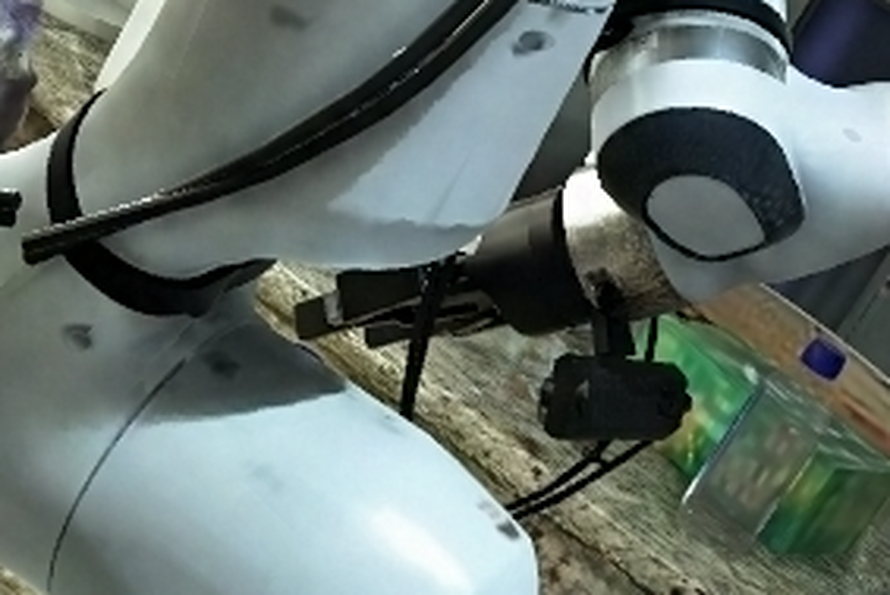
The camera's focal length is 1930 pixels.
- the clear plastic water bottle seen at (772, 464) est. width: 6 centimetres
- camera-to-clear plastic water bottle seen at (772, 464) distance: 144 centimetres
- length estimate for the clear plastic water bottle seen at (772, 464): 15 centimetres
